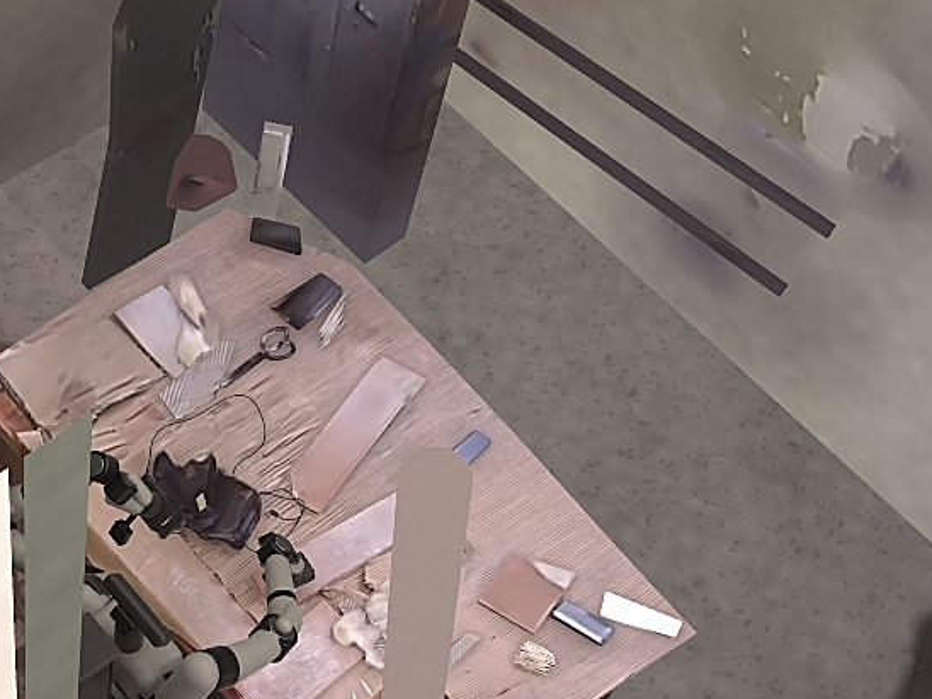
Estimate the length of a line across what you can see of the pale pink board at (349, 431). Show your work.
Actual span ≈ 12.4 cm
Edge pixels: (332, 418), (370, 449)
Span in pixels = √((370 - 332)² + (449 - 418)²) = 49 px
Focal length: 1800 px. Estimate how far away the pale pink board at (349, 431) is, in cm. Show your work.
Depth = focal length × actual span / span in pixels = 1800 × 12.4 / 49 = 455.5 cm
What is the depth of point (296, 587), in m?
4.169
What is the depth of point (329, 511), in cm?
437.0
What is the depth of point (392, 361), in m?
4.591
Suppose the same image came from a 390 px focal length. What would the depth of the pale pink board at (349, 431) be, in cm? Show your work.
Depth = focal length × actual span / span in pixels = 390 × 12.4 / 49 = 98.7 cm
